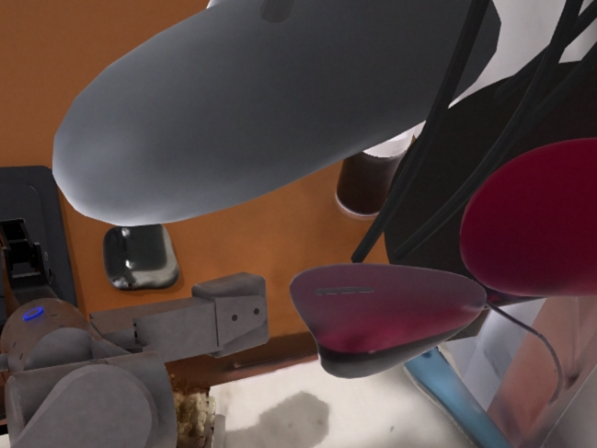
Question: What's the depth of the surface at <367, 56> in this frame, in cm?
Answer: 68.0 centimetres

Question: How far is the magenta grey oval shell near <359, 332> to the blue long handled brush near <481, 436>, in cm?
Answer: 30.4 centimetres

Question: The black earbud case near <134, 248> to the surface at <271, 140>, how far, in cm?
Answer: 39.3 centimetres

